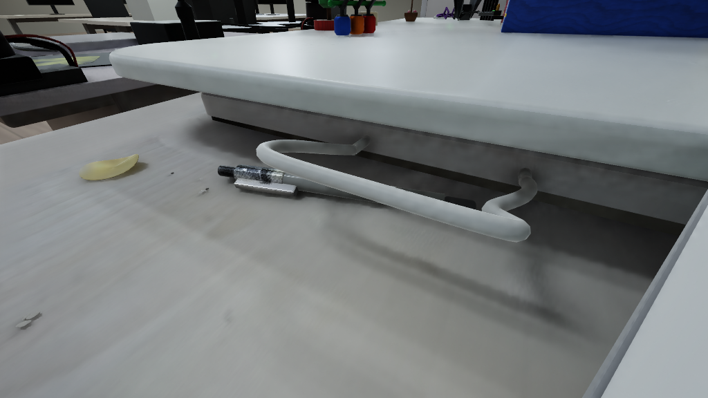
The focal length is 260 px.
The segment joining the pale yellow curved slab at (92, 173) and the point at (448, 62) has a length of 21.4 centimetres.
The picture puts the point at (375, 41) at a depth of 22.1 centimetres.
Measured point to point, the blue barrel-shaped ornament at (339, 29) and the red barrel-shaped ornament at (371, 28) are 4.1 centimetres apart.
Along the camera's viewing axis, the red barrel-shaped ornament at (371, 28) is 27.8 centimetres out.
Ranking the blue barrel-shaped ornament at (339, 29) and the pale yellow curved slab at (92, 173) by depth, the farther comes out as the blue barrel-shaped ornament.
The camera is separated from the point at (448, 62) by 13.9 centimetres.
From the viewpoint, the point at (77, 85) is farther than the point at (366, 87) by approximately 22.1 centimetres.
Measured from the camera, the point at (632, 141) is 7.0 centimetres away.
